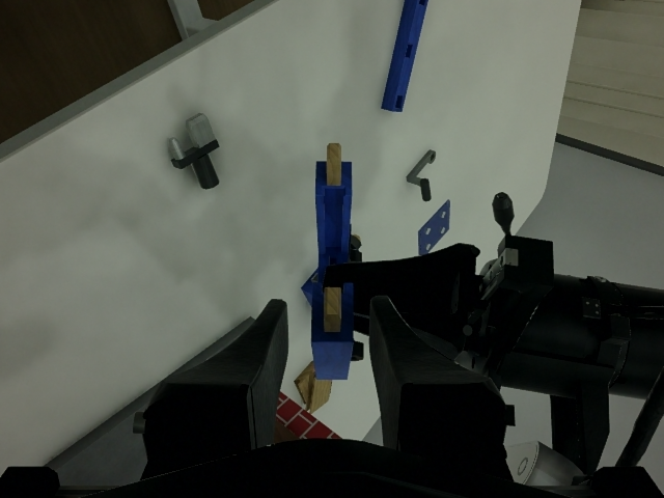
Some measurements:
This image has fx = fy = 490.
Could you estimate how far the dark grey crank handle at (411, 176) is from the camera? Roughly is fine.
about 49 centimetres
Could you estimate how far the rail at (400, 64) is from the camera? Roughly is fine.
about 39 centimetres
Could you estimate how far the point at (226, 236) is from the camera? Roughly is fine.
about 33 centimetres
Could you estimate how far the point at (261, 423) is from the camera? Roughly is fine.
about 13 centimetres
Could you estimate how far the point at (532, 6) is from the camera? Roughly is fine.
about 57 centimetres
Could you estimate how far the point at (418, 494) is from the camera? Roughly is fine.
about 9 centimetres
